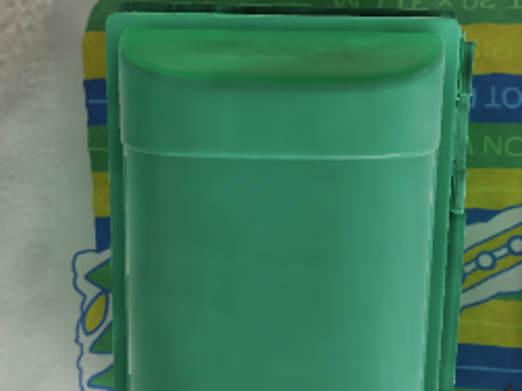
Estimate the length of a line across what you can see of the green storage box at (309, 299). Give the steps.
Real size ≈ 8.3 cm
Edges: (112, 294), (459, 303)
Size in the image = √((459 − 112)² + (303 − 294)²) = 347 px
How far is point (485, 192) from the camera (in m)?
0.319
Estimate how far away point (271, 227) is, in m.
0.225
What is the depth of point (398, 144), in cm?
22.3
